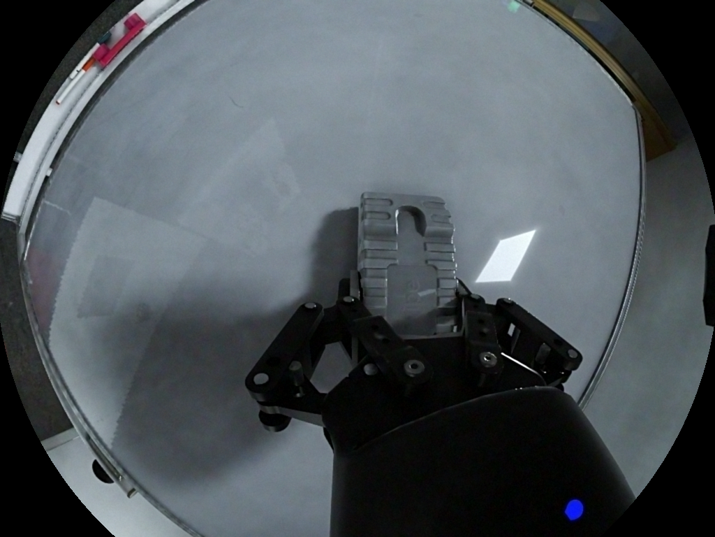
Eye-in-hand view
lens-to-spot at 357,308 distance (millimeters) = 118
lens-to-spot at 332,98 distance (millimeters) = 197
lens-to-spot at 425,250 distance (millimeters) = 138
